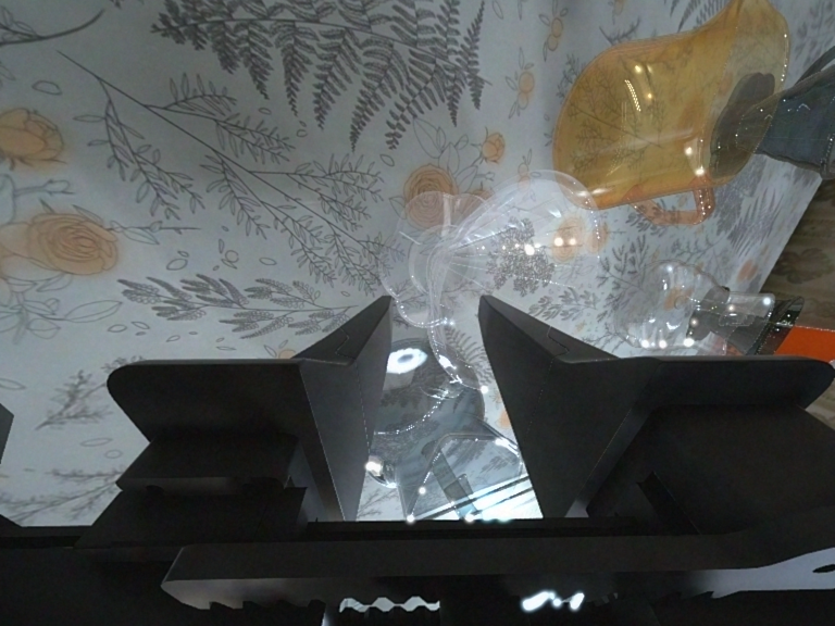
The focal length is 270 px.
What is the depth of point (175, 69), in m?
0.11
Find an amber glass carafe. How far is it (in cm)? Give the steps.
Pixel: (625, 137)
Edges: (606, 49), (753, 155)
Apparent span = √((753 − 606)² + (155 − 49)²) = 181 px
Real span ≈ 11.0 cm
Depth = focal length × real span ÷ apparent span = 270 × 11.0 ÷ 181 = 16.4 cm
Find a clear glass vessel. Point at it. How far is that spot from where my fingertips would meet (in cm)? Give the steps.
Where the fingertips would meet: pixel (436, 306), depth ≈ 11.3 cm
Clear glass vessel: pixel (711, 316), depth ≈ 25.6 cm
Ahead = object depth − fingertip depth = 25.6 − 11.3 = 14.3 cm
Right of the fingertips ≈ 27.2 cm
Down from the fingertips ≈ 0.6 cm
Distance = √(ahead² + right² + down²) = √(14.3² + 27.2² + 0.6²) = 30.7 cm
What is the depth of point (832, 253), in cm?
49.4
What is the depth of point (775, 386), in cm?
4.1
